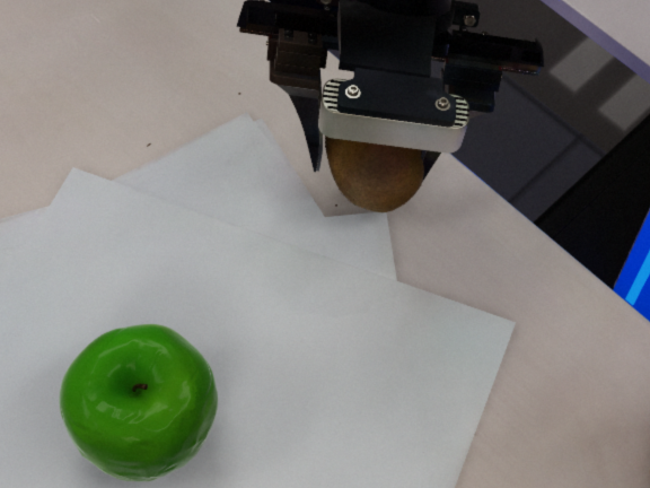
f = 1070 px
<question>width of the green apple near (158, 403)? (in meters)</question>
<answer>0.078 metres</answer>
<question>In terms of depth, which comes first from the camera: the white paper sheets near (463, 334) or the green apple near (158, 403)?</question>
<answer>The green apple</answer>
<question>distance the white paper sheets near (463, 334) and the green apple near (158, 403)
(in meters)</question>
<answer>0.187 metres</answer>
